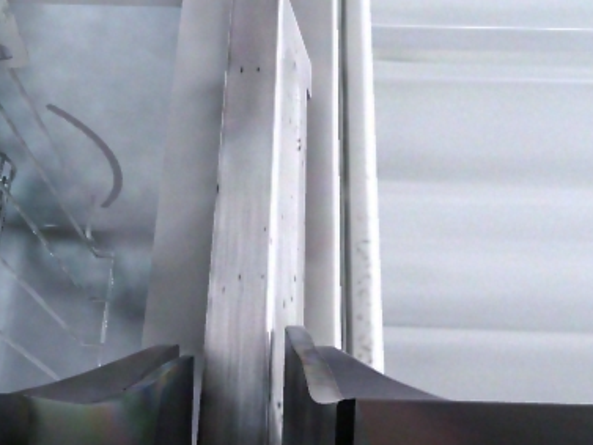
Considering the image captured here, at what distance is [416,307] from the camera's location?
0.587m

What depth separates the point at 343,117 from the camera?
0.587 ft

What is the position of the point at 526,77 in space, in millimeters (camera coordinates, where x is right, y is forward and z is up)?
(243, 727, 153)

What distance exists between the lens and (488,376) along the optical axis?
0.550 m

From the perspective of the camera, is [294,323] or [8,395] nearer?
[8,395]

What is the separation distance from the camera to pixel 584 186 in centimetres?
67.4

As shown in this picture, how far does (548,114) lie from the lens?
2.256 feet

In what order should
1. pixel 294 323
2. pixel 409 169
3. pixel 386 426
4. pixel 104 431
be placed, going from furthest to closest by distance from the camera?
pixel 409 169, pixel 294 323, pixel 104 431, pixel 386 426

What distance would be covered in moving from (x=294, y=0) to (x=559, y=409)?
14.6cm

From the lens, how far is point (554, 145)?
686mm

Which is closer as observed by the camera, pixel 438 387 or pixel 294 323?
pixel 294 323

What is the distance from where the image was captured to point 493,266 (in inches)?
23.97

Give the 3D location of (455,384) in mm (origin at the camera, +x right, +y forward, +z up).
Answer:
(127, 547, -130)

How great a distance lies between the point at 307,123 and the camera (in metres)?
0.148

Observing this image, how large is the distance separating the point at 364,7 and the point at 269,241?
0.112m

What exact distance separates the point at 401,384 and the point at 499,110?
26.05 inches

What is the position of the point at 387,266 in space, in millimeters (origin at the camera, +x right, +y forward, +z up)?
(81, 606, -39)

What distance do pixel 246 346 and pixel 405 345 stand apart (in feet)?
1.580

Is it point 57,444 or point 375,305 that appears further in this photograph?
point 375,305

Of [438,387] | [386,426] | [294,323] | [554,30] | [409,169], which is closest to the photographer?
[386,426]

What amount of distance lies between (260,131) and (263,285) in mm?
28

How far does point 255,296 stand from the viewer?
0.338 ft

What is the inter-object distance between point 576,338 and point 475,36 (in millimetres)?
337
